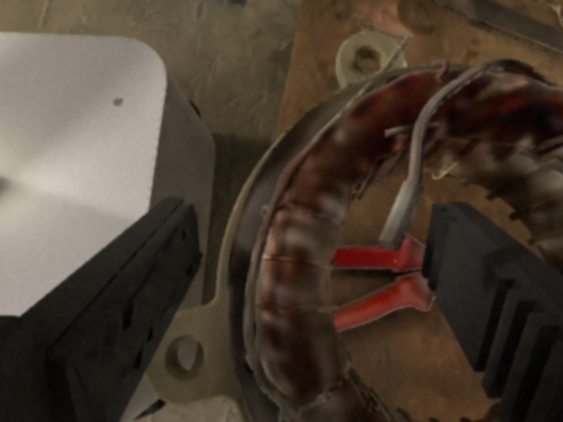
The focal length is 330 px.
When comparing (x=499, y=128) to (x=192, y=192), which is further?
(x=192, y=192)

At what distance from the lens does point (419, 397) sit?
0.223 m

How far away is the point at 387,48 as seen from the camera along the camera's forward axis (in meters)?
0.087

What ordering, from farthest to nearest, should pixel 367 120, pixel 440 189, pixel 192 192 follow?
pixel 192 192 → pixel 440 189 → pixel 367 120

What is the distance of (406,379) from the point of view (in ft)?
0.741

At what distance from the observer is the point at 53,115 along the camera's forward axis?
47.1 cm

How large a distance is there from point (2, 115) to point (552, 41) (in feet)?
2.132

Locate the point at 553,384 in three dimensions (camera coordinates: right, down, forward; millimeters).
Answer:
(27, 17, 32)

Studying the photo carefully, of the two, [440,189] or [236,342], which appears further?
[440,189]

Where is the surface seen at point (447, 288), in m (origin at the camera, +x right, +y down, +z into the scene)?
(0.029, 0.013, 0.056)

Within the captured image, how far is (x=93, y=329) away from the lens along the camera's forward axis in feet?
0.121

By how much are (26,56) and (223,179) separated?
38.8cm

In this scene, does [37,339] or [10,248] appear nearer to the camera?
[37,339]

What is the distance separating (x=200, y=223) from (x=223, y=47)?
482mm

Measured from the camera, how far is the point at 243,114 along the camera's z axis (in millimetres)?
795

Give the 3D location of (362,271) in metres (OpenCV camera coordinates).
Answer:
(0.061, 0.044, 0.242)

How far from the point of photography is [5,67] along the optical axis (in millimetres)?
492

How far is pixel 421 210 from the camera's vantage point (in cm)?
24.7

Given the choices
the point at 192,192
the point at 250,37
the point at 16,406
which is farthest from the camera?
the point at 250,37

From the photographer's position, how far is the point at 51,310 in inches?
1.50

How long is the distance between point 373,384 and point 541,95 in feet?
0.728

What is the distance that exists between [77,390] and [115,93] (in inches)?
20.32

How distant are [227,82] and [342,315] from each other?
0.732 meters
